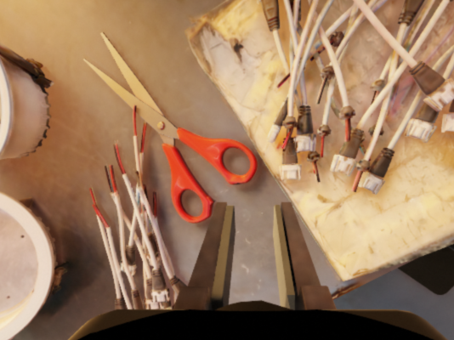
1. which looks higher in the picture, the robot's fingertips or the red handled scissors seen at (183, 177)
The red handled scissors seen at (183, 177)
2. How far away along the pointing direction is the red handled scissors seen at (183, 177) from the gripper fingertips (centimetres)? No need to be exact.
11 cm
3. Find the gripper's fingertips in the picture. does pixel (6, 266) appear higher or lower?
Lower
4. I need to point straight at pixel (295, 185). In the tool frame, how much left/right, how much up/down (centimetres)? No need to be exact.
Right: 3 cm, down: 4 cm
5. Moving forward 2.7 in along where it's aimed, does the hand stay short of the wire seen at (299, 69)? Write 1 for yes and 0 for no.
1
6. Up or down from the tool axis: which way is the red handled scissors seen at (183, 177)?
Down
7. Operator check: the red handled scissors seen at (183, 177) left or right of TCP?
Left
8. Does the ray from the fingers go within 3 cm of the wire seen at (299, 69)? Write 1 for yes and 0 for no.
0
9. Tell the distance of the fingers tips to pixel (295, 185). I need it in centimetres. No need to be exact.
10 cm
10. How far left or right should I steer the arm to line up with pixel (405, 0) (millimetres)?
Right: 96 mm
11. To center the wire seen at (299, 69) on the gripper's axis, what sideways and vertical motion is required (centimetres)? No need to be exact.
Right: 3 cm, up: 5 cm
